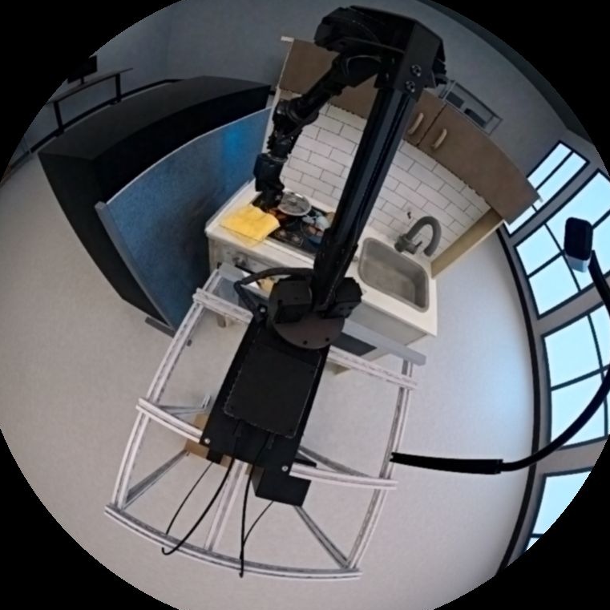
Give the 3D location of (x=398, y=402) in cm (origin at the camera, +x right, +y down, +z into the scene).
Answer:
(19.3, 20.1, 41.0)

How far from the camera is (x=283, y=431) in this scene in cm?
23.5

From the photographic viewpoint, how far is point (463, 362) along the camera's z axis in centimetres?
145.7

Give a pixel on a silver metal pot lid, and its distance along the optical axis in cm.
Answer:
(289, 203), 55.0 cm

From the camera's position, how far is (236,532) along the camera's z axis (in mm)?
637

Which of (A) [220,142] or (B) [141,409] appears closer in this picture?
(B) [141,409]

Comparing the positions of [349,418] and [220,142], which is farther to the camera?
[349,418]

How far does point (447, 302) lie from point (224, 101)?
2.003 m

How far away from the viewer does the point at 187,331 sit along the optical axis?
344 millimetres

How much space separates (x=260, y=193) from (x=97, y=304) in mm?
1110

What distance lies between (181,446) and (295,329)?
3.131 ft

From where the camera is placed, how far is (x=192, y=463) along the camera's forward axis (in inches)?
29.53

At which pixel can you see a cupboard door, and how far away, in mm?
(456, 141), 282 mm

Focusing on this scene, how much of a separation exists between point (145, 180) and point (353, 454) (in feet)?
4.397

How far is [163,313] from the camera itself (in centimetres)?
67.8

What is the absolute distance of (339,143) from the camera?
0.471 meters

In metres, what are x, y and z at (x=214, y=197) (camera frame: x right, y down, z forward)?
(-0.326, -0.386, 0.711)

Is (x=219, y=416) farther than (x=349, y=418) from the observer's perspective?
No

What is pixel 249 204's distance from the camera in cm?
53.8
